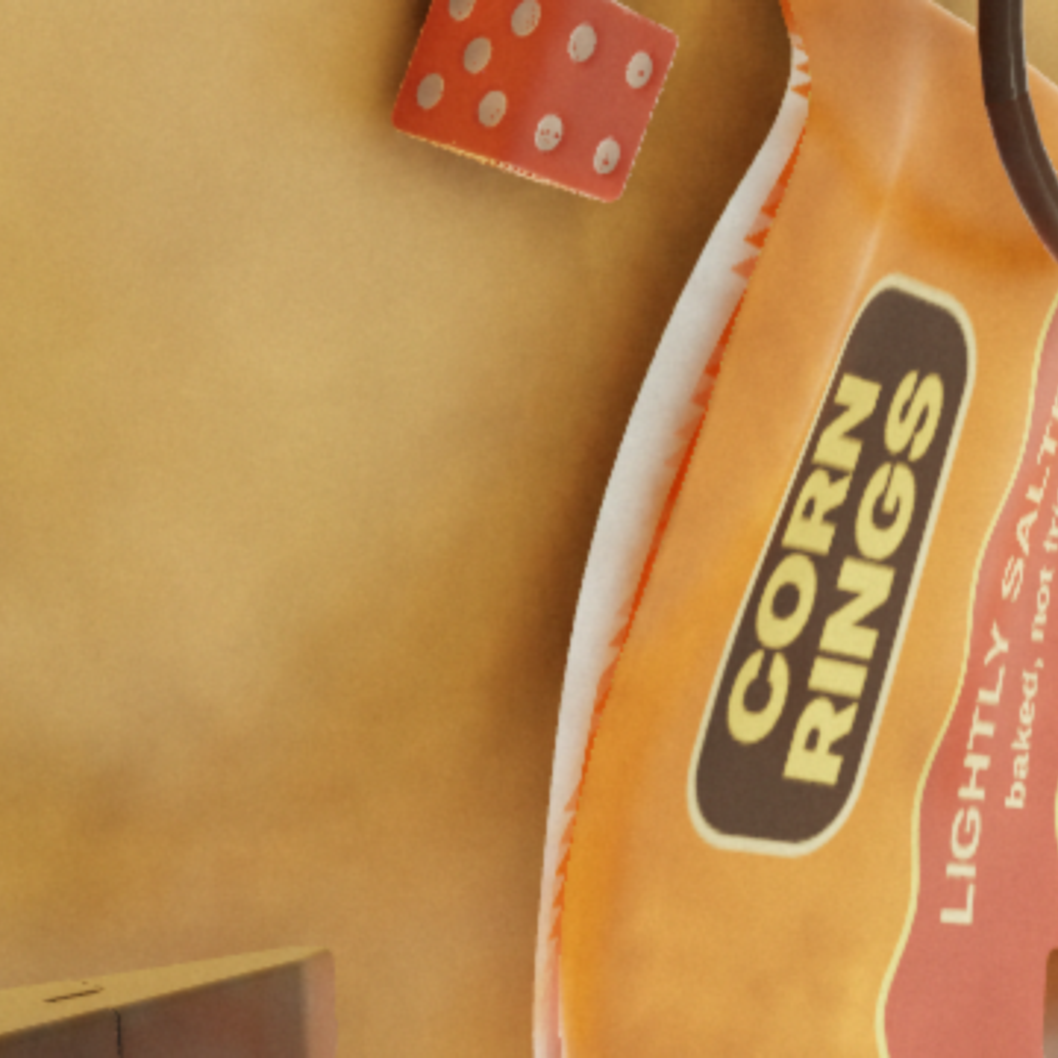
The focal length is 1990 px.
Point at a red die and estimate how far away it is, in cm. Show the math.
Pixel: (486, 104)
Edges: (420, 34), (649, 118)
Size in pixels = sqrt((649 - 420)^2 + (118 - 34)^2) = 244 px
True size: about 2.0 cm
Distance = focal length * true size / size in pixels = 1990 * 2.0 / 244 = 16.3 cm
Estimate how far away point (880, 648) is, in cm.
20.7
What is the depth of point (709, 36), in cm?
18.7
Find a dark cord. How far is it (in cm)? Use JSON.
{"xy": [1015, 101], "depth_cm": 17.5}
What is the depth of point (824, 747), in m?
0.205
